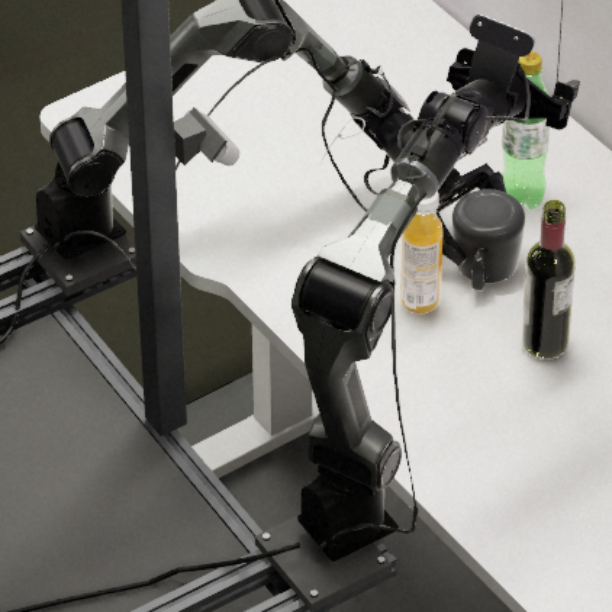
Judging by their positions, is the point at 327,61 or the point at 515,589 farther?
the point at 327,61

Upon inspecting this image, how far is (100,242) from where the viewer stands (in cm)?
397.9

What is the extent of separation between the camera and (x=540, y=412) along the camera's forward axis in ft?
12.582

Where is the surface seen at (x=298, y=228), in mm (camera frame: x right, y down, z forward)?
(-11, -103, 4078)

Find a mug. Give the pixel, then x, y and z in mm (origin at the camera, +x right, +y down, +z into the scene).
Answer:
(485, 248), at (230, -73, 3949)

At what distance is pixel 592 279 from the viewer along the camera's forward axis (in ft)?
13.145

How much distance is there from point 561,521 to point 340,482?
0.308m

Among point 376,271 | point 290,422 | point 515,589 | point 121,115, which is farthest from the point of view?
point 290,422

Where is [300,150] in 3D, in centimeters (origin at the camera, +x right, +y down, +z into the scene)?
(-0.7, -21.2, 419.1)

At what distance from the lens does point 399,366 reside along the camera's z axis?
3894mm

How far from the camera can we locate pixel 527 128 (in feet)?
13.083

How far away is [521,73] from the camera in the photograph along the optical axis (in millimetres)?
3497

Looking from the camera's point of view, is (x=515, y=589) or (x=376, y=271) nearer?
(x=376, y=271)

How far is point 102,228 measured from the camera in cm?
397.0

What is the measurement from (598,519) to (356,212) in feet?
2.025

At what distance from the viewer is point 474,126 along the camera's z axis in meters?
3.410

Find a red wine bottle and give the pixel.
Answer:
[550, 331]

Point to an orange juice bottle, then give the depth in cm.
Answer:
(415,283), 391.7 cm

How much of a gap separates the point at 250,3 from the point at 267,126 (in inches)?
15.59

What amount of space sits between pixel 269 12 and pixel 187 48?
0.111 m
